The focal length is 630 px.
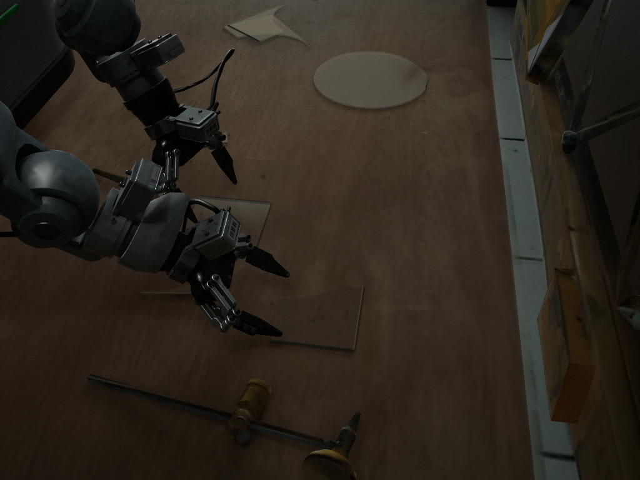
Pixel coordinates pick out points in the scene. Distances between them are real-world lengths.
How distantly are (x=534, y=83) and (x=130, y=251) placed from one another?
708mm

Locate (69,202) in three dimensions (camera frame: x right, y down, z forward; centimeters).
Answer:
(-25.8, -3.9, 64.9)

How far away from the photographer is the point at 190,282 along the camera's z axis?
722 millimetres

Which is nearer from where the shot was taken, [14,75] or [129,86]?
[129,86]

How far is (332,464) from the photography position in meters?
0.599

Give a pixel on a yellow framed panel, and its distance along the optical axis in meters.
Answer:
(546, 37), 1.000 meters

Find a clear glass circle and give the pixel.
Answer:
(371, 74)

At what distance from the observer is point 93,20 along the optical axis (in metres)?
0.767

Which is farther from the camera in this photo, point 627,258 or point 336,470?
point 627,258

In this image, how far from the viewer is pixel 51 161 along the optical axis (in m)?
0.650

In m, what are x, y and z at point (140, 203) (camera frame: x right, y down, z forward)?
(-0.187, -0.038, 0.657)

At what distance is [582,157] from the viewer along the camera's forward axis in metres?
0.835

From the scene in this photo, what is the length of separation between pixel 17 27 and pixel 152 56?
0.363 m

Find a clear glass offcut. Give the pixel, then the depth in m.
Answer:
[297, 315], 0.803 m

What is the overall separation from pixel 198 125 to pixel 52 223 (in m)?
0.248

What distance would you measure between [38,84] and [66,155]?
0.472 metres

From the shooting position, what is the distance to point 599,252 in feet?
2.363

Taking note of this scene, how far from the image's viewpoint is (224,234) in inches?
26.78

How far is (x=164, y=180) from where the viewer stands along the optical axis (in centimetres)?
85.0

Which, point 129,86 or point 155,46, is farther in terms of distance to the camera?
point 129,86
